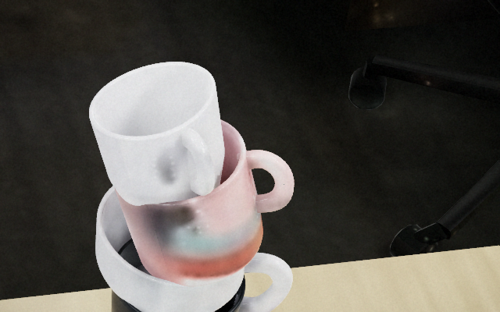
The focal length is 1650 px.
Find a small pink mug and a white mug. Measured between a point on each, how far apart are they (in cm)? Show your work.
Small pink mug: pixel (199, 240), depth ≈ 82.6 cm
White mug: pixel (150, 126), depth ≈ 85.3 cm
Difference across the image ≈ 6.3 cm
Depth difference = 85.3 - 82.6 = 2.7 cm
Total distance = √(difference across the image² + depth difference²) = √(6.3² + 2.7²) = 6.9 cm
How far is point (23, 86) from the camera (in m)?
2.609
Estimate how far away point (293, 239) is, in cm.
245.3
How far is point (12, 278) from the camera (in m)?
2.309
